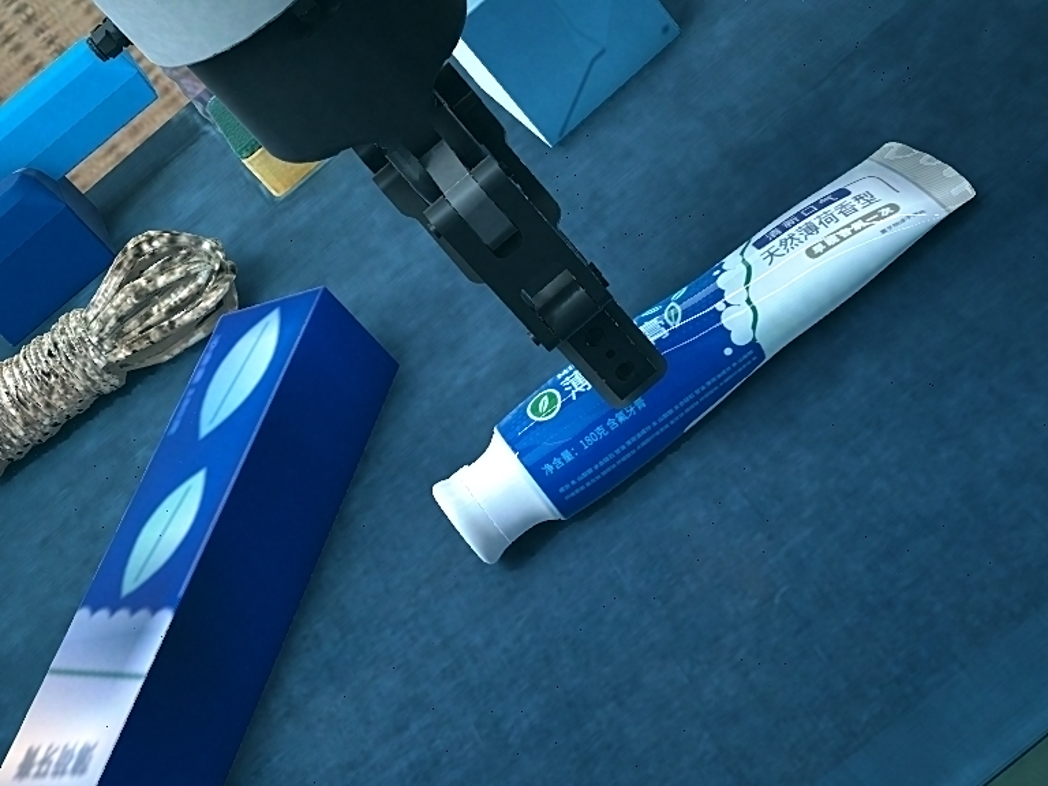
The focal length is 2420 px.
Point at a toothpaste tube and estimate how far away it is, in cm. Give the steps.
Location: (572, 440)
Edge pixels: (457, 530), (936, 158)
Apparent size = sqrt((936 - 457)^2 + (530 - 158)^2) = 606 px
Actual size ≈ 19.8 cm
Distance from the camera = focal length * actual size / apparent size = 2420 * 19.8 / 606 = 79.1 cm
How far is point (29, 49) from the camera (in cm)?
184.9
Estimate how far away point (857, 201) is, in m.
0.78
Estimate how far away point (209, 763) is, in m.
0.80
